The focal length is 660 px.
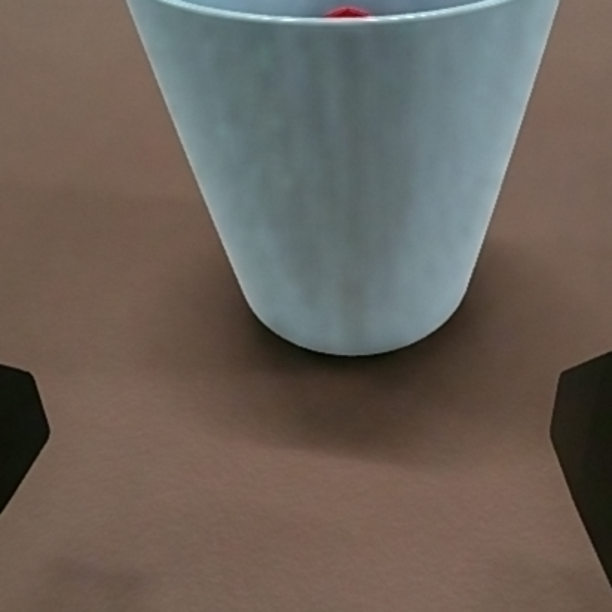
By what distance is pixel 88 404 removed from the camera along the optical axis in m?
0.148

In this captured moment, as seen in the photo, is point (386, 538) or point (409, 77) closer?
point (409, 77)

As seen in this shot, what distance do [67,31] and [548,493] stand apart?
283mm

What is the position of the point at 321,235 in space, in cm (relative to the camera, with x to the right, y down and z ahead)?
(0.3, -1.2, 11.7)

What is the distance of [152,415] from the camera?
0.145 m

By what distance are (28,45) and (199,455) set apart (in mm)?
233

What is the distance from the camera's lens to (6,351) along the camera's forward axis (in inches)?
6.39

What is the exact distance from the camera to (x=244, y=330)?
0.528 feet

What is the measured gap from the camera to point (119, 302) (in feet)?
0.563

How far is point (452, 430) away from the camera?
135 mm

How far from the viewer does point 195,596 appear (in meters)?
0.115

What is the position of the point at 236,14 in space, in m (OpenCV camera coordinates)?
(-0.009, -0.039, 0.089)

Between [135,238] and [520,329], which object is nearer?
[520,329]

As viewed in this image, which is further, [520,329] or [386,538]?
[520,329]

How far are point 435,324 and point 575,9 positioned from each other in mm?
222

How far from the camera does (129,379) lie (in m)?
0.153

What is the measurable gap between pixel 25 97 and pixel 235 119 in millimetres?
188
